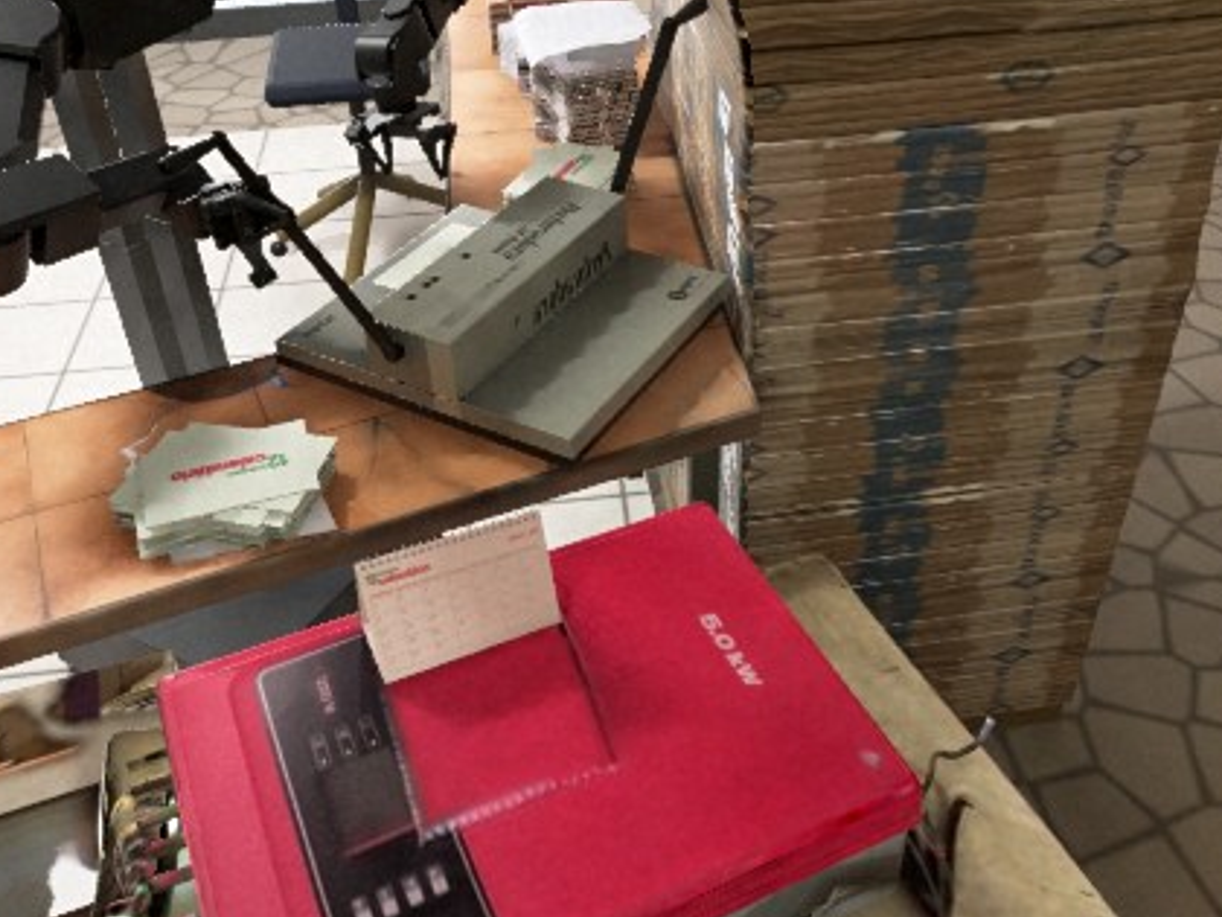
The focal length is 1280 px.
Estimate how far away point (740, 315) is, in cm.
183.0
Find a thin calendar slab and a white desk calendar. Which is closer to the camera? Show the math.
Thin calendar slab: at (266, 467), depth ~ 154.3 cm
White desk calendar: at (405, 598), depth ~ 128.9 cm
Comparison: 128.9 < 154.3
Closer to the camera: white desk calendar
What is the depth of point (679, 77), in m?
2.159
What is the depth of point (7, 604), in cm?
143.6
